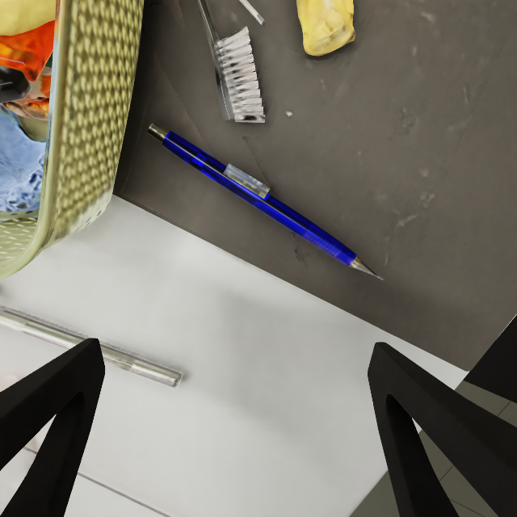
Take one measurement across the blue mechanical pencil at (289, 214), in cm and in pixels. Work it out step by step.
Actual size ≈ 13.1 cm
Edge pixels: (150, 125), (368, 265)
Size in the image = √((368 − 150)² + (265 − 125)²) = 259 px
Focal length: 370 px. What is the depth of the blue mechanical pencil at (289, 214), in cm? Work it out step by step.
Distance = focal length × actual size / size in the image = 370 × 13.1 / 259 = 18.7 cm
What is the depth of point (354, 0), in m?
0.168
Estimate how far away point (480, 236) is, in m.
0.191
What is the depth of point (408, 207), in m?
0.190
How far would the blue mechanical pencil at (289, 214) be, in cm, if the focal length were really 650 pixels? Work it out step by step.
Distance = focal length × actual size / size in the image = 650 × 13.1 / 259 = 32.9 cm
